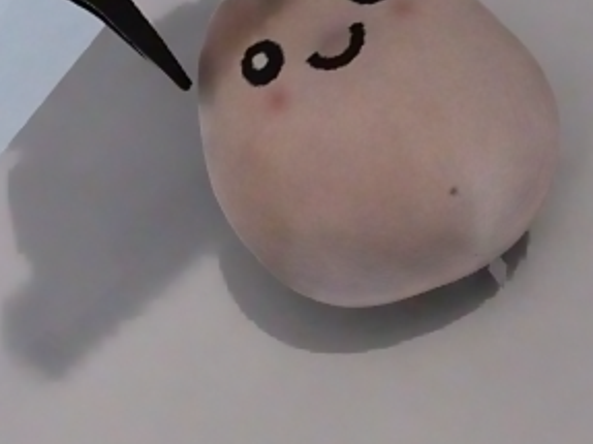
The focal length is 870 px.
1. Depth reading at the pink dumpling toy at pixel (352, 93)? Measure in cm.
20 centimetres
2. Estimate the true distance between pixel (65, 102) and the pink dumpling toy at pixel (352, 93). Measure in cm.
16 centimetres
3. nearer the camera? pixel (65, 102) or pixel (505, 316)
Pixel (505, 316)
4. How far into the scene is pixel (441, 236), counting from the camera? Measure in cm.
20 centimetres
